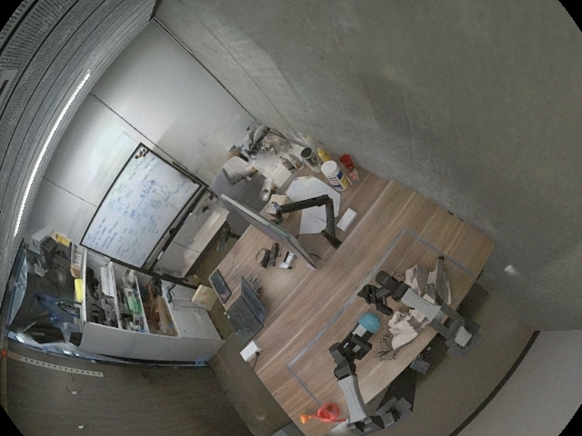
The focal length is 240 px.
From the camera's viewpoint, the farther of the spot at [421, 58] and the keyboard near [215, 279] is the keyboard near [215, 279].
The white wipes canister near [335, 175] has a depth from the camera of 1.47 m.
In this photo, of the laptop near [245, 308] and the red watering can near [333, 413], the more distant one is the laptop.
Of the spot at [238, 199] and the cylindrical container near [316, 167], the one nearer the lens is the cylindrical container near [316, 167].
